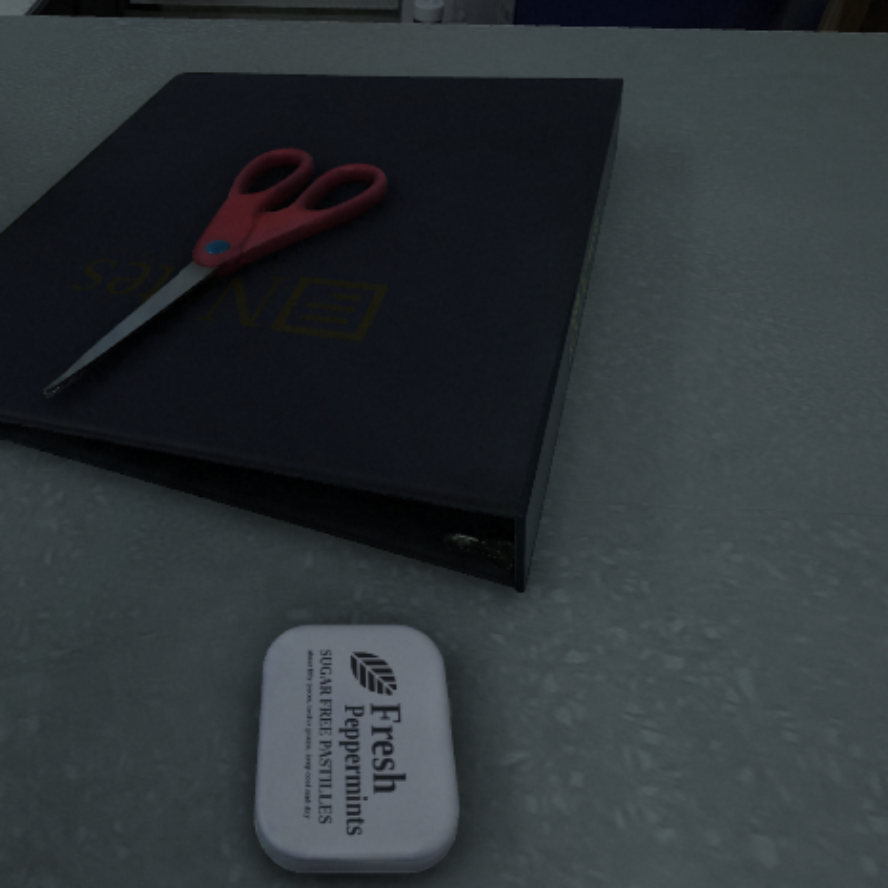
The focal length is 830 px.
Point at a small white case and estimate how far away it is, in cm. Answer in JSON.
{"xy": [383, 685], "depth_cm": 21.8}
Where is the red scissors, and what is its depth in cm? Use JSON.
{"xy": [260, 225], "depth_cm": 34.2}
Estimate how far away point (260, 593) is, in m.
0.25
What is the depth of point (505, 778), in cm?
21.5
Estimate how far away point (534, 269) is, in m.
0.31
